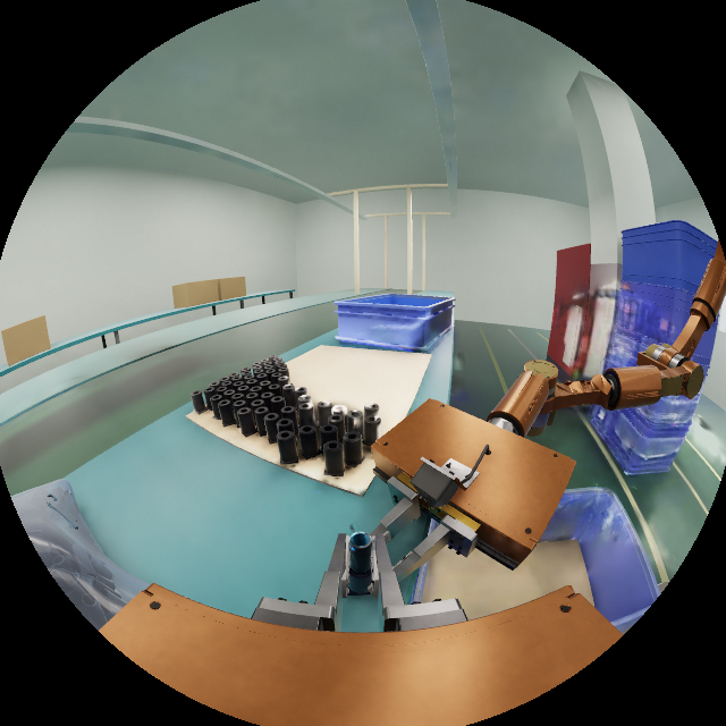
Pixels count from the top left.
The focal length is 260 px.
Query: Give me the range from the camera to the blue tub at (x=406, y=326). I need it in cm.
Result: It's about 65.0 cm away.
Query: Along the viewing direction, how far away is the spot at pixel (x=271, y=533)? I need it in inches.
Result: Looks like 7.0 in.
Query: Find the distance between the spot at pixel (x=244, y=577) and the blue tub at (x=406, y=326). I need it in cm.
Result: Just about 61.1 cm.
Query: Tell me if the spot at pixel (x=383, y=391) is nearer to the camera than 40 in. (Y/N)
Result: Y
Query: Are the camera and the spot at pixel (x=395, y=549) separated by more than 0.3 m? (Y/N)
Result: N
